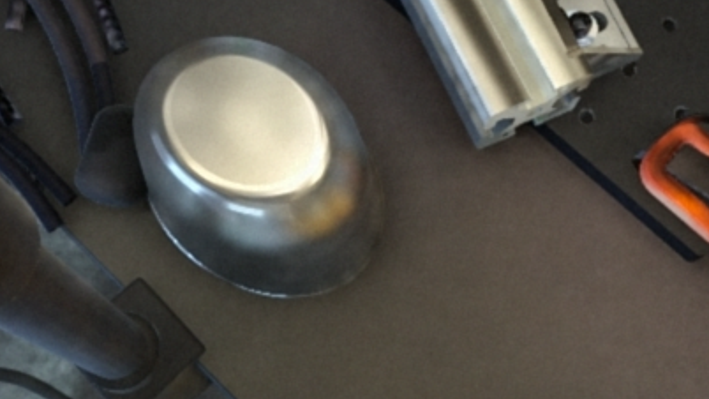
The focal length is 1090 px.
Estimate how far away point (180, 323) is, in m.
0.363
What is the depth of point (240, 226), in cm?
33.2
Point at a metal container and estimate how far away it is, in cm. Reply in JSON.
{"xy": [281, 188], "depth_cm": 32.9}
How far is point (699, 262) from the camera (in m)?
0.396
